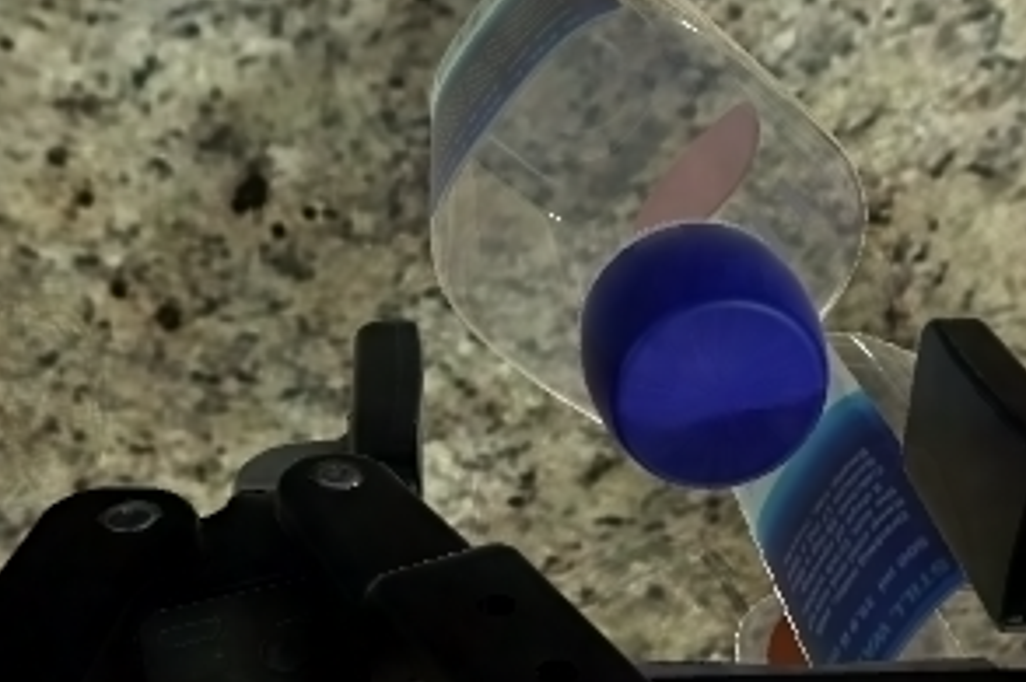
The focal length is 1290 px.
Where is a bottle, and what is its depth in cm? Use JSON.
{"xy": [583, 131], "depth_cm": 18.5}
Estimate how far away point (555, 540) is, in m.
0.384
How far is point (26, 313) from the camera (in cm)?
34.4
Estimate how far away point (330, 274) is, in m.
0.343
